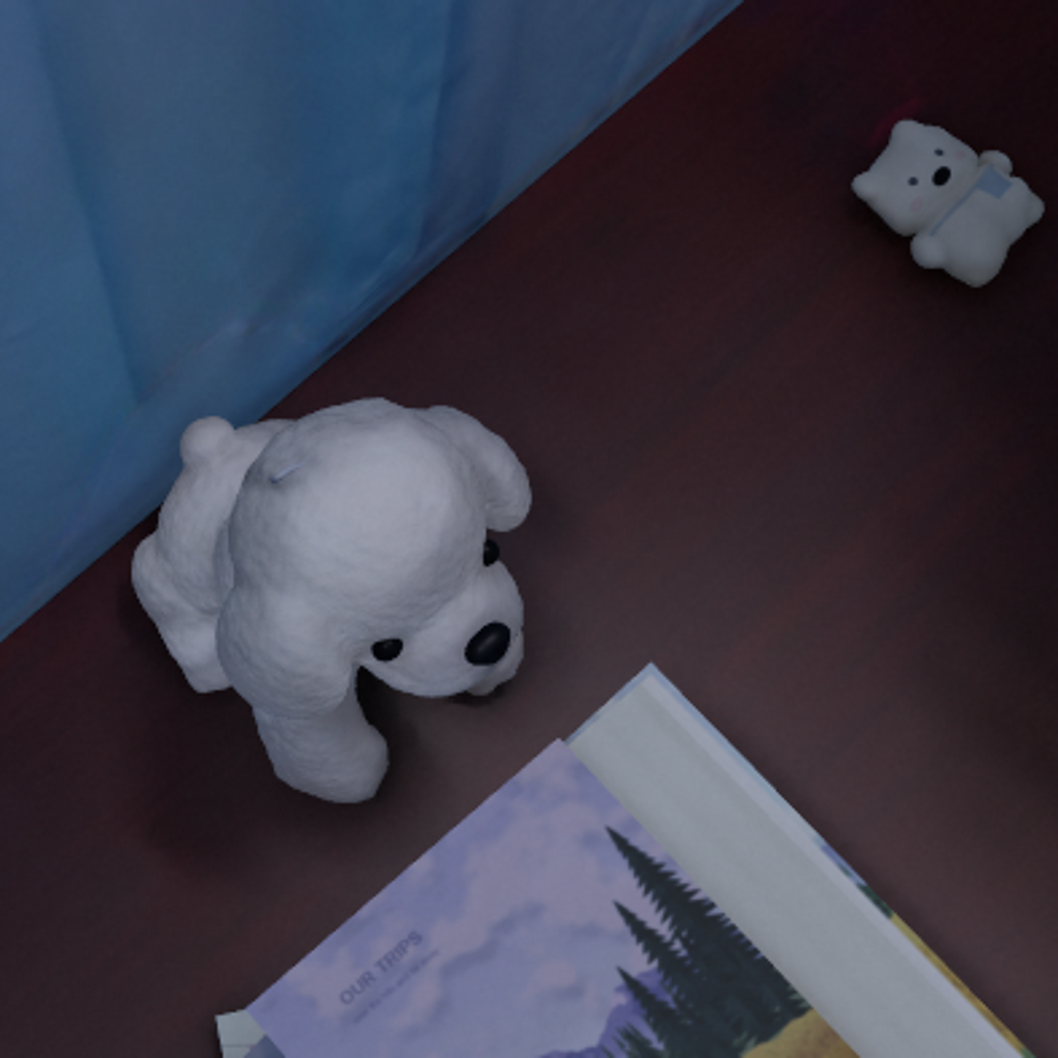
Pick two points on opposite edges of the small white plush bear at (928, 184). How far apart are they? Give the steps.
True span ≈ 6.8 cm
Opposite edges: (884, 150), (1009, 245)
Span in pixels = √((1009 − 884)² + (245 − 150)²) = 157 px
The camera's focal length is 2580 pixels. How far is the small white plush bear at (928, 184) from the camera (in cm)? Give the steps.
Depth = focal length × true span / span in pixels = 2580 × 6.8 / 157 = 111.7 cm
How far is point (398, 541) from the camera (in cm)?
89.1
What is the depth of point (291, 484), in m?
0.898
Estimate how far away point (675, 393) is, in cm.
110.3
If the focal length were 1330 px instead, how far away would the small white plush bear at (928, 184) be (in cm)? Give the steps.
Depth = focal length × true span / span in pixels = 1330 × 6.8 / 157 = 57.6 cm
